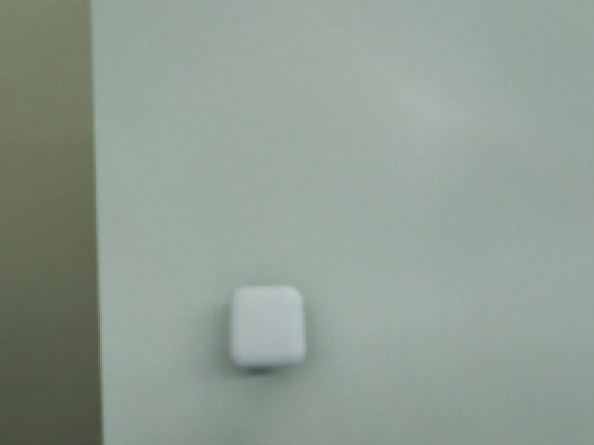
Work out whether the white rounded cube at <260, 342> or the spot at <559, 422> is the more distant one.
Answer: The more distant is the spot at <559, 422>.
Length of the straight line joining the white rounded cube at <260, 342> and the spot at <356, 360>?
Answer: That's roughly 6.3 cm.
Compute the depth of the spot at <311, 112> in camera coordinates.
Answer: Somewhere near 23.6 cm.
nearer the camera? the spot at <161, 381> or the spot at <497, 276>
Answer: The spot at <161, 381>, I think.
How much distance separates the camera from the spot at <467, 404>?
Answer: 18.3 cm or so.
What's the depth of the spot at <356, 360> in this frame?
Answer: It's 18.3 cm away.
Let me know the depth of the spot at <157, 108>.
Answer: About 22.2 cm.
